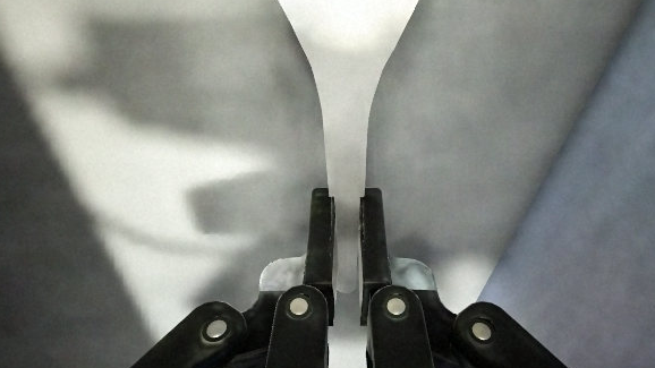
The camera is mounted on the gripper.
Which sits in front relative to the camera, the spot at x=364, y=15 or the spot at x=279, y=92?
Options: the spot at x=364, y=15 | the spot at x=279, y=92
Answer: the spot at x=364, y=15
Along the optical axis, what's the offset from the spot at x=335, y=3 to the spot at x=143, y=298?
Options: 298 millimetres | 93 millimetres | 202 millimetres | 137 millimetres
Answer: 137 millimetres
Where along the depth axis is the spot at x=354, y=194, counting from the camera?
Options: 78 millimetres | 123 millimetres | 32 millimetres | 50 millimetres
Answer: 123 millimetres
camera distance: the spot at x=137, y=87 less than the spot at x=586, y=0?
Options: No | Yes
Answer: No
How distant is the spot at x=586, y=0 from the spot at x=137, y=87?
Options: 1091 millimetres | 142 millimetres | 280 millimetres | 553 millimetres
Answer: 142 millimetres
